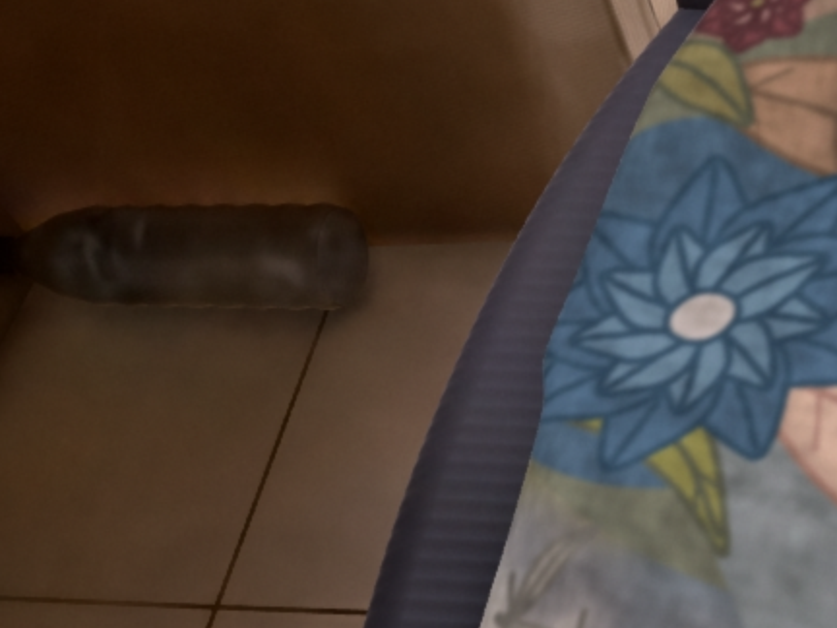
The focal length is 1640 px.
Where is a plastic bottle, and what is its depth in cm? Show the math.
Position in the image: (105, 258)
Edge pixels: (179, 205), (179, 306)
Apparent size = 306 - 205 = 101 px
Actual size ≈ 7.6 cm
Depth = focal length × actual size / apparent size = 1640 × 7.6 / 101 = 123.4 cm
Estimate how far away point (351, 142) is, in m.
1.19
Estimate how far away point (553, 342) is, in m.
0.48
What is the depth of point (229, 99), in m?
1.18
